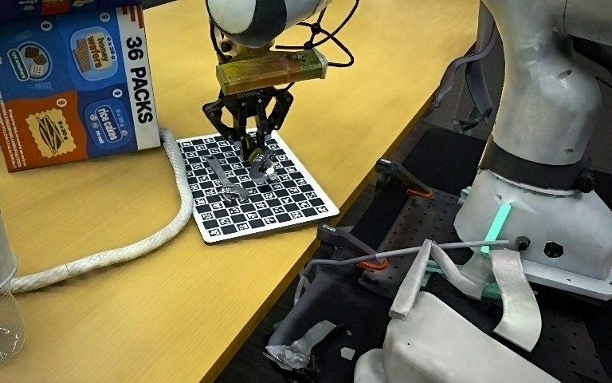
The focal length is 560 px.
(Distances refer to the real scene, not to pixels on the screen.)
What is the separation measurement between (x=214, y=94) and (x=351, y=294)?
638 mm

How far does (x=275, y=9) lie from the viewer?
1.923 ft

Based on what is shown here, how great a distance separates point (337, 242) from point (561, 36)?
1.186ft

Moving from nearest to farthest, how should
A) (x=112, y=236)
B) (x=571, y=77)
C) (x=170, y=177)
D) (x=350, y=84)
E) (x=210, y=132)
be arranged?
(x=571, y=77)
(x=112, y=236)
(x=170, y=177)
(x=210, y=132)
(x=350, y=84)

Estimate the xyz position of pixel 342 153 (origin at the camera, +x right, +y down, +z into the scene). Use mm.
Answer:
(65, -68, 1013)

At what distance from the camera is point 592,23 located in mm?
575

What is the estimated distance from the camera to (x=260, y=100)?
81.5 centimetres

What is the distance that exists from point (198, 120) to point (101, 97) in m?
0.234

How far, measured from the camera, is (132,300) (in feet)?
2.136

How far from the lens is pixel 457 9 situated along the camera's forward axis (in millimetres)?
2089

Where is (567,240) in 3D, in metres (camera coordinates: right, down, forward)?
(0.317, 0.059, 0.681)

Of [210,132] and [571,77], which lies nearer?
[571,77]

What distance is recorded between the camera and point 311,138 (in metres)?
1.054

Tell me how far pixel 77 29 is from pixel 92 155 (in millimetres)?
202

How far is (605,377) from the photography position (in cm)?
62.9

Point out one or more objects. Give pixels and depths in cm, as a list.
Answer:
- white flexible tube [166, 234]: 73.8 cm

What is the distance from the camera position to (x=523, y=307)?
1.933 ft
